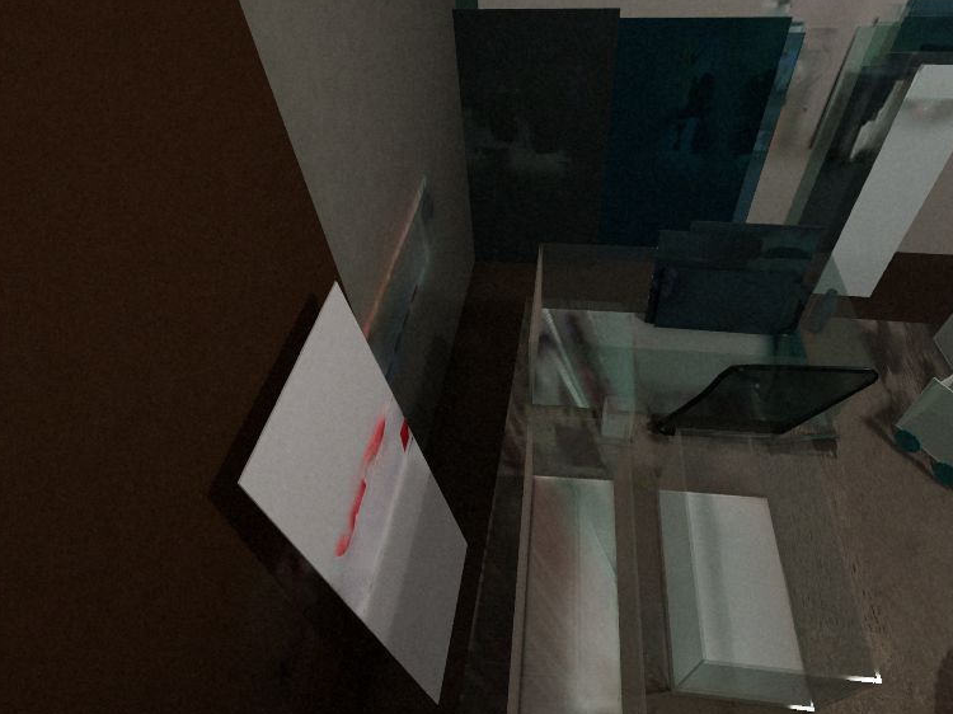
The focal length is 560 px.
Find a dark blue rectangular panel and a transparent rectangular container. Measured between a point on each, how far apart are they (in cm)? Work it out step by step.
Dark blue rectangular panel: pixel (723, 257), depth ~ 133.1 cm
Transparent rectangular container: pixel (723, 576), depth ~ 107.0 cm
Difference across the image ~ 65.3 cm
Depth difference = 133.1 - 107.0 = 26.1 cm
Distance = sqrt(difference across the image**2 + depth difference**2) = sqrt(65.3**2 + 26.1**2) = 70.3 cm
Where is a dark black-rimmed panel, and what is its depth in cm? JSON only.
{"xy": [751, 397], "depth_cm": 118.1}
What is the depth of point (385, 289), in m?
1.60
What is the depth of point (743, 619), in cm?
102.0
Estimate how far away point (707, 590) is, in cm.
105.6
